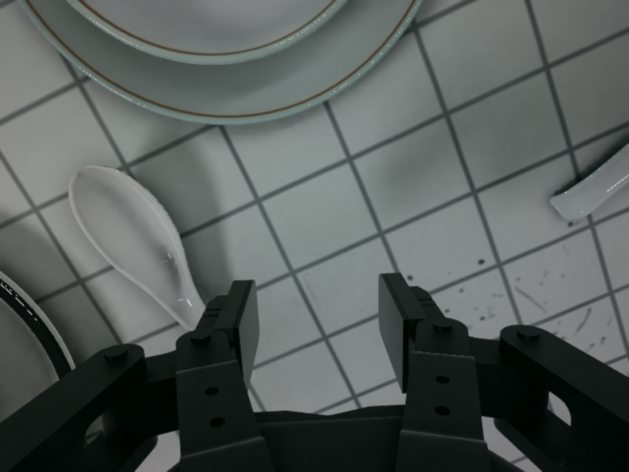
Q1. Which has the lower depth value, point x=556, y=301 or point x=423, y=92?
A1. point x=423, y=92

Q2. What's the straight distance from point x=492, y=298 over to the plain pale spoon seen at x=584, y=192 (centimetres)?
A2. 6.6 centimeters

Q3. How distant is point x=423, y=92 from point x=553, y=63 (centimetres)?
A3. 5.8 centimeters

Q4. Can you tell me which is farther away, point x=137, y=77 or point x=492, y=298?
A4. point x=492, y=298

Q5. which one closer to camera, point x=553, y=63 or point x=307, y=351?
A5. point x=553, y=63

